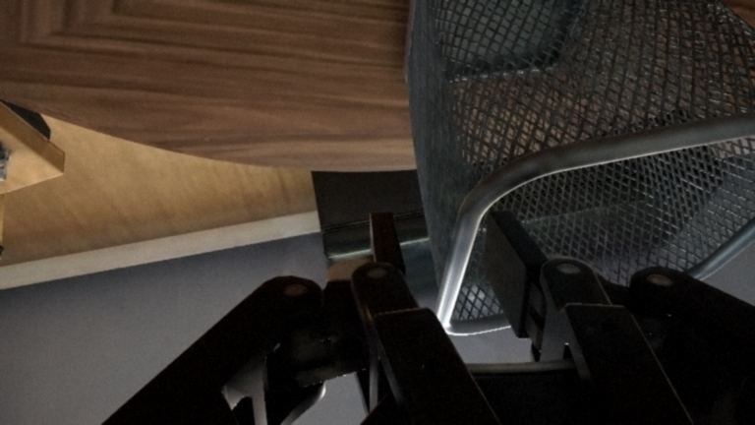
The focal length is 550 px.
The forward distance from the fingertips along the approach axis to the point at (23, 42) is 0.050 metres.
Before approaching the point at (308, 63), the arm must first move 0.042 metres to the left and 0.045 metres up.
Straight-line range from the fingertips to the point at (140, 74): 0.132 metres.
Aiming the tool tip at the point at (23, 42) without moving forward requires 0.138 metres to the left and 0.055 metres up.
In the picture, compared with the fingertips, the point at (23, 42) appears higher.
